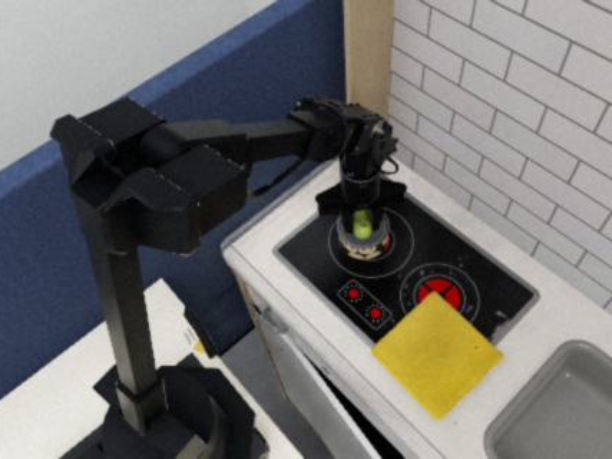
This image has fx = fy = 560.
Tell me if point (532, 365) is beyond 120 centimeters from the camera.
No.
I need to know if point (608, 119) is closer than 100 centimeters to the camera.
Yes.
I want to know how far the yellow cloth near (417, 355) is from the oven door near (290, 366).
30.5 centimeters.
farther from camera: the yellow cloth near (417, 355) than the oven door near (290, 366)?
No.
